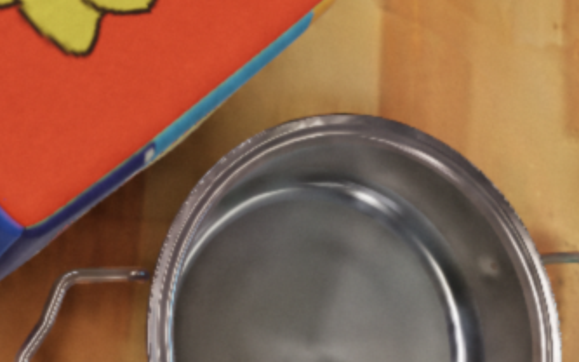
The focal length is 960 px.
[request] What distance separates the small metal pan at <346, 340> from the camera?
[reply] The depth is 234 millimetres.
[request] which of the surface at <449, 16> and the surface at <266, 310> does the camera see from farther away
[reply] The surface at <449, 16> is the farther one.
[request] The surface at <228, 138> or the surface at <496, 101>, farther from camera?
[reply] The surface at <496, 101>, it's more distant.
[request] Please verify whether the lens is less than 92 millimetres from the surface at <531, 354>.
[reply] no
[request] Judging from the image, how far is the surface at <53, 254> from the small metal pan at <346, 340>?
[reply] Best guess: 73 millimetres.
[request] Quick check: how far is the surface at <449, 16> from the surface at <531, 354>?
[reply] I'd say 100 millimetres.
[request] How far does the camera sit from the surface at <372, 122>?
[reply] Its depth is about 219 millimetres.
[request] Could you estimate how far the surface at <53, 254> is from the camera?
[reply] Depth: 212 millimetres.
